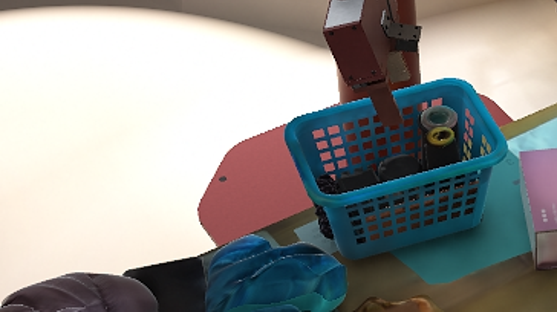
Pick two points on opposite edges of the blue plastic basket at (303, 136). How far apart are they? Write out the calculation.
Real size ≈ 24.1 cm
Opposite edges: (307, 193), (504, 138)
Size in pixels = √((504 - 307)² + (193 - 138)²) = 205 px
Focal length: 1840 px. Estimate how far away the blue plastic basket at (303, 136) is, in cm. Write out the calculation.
Depth = focal length · real size / size in pixels = 1840 · 24.1 / 205 = 216.3 cm
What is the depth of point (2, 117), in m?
3.636
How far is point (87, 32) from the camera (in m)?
3.858
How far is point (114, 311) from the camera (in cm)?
205.8
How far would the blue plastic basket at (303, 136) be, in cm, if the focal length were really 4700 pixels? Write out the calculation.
Depth = focal length · real size / size in pixels = 4700 · 24.1 / 205 = 552.5 cm
